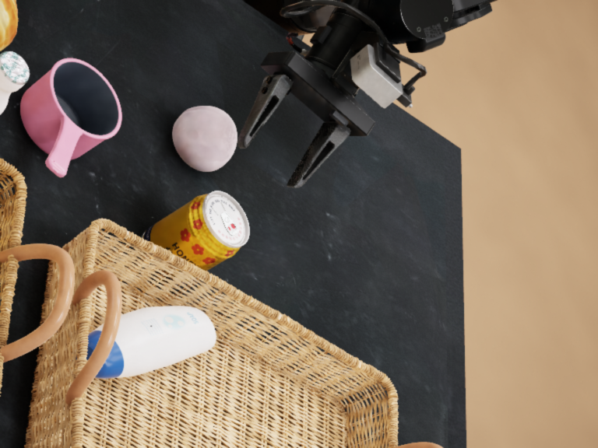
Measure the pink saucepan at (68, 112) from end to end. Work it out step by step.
Real span: about 8.0 cm
Edge pixels: (40, 78), (95, 146)
Apparent span = sqrt((95 - 40)^2 + (146 - 78)^2) = 87 px
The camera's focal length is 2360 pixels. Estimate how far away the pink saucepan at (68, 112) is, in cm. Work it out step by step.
Distance from the camera = focal length * real span / apparent span = 2360 * 8.0 / 87 = 217.0 cm
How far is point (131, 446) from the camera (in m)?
2.054
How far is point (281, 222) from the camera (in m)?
2.374
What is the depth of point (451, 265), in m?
2.556
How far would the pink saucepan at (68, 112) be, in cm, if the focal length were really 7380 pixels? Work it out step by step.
Distance from the camera = focal length * real span / apparent span = 7380 * 8.0 / 87 = 678.6 cm
